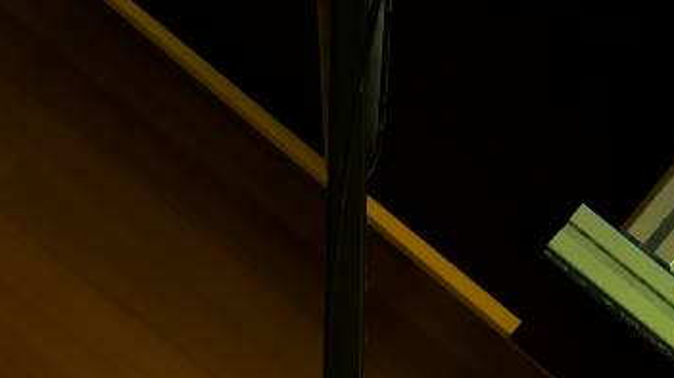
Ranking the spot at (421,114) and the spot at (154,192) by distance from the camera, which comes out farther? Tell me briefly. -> Looks like the spot at (154,192).
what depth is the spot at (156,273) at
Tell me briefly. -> I'd estimate 2.15m.
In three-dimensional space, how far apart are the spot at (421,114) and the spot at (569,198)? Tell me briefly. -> Roughly 0.12m.
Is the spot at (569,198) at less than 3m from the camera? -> yes
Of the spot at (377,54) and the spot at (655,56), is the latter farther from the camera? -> yes
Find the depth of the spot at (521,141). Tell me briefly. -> It's 1.44m away.
